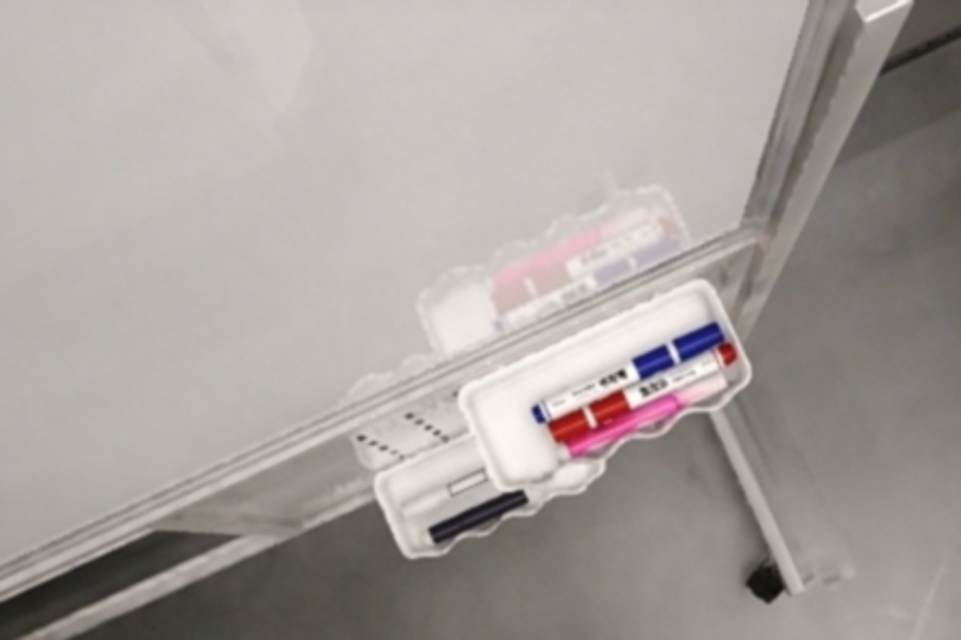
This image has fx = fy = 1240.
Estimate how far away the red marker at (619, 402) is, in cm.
88.0
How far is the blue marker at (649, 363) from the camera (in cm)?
87.9
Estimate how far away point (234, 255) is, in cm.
44.3
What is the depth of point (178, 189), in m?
0.372
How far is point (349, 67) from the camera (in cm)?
34.3
